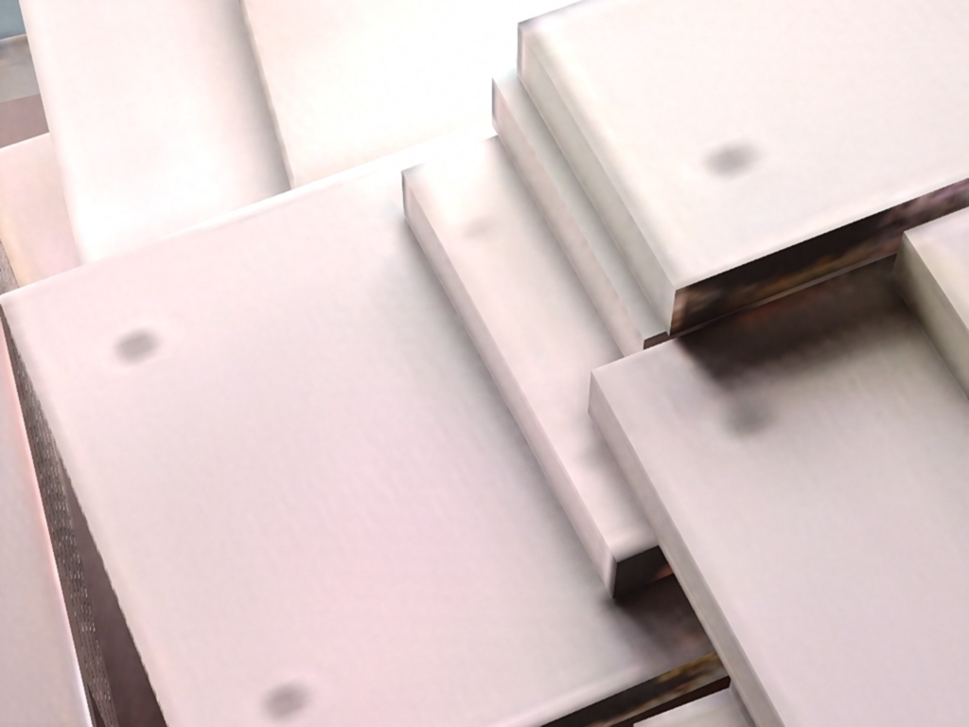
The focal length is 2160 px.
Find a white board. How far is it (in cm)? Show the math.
Pixel: (511, 279)
Opposite edges: (500, 391), (610, 332)
Size in the image = √((610 - 500)² + (391 - 332)²) = 125 px
True size ≈ 2.9 cm
Distance = focal length × true size / size in the image = 2160 × 2.9 / 125 = 50.1 cm
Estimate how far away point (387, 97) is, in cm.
55.9
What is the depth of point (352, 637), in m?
0.461
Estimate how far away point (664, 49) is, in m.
0.475
